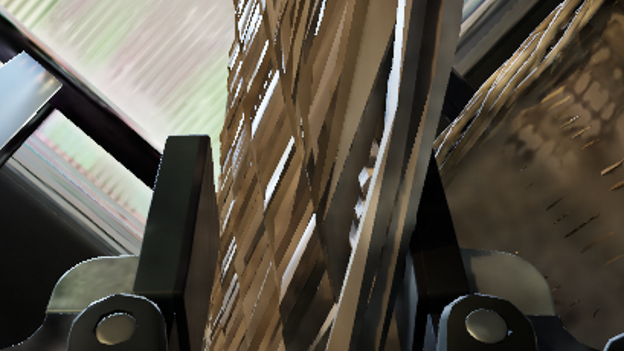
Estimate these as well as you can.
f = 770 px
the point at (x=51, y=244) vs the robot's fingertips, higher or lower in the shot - Lower
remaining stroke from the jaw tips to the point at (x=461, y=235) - 271 mm
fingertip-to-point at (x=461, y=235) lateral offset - Right by 109 mm
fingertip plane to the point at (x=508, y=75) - 309 mm
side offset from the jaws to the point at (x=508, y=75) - Right by 132 mm
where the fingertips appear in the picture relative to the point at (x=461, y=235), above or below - Above
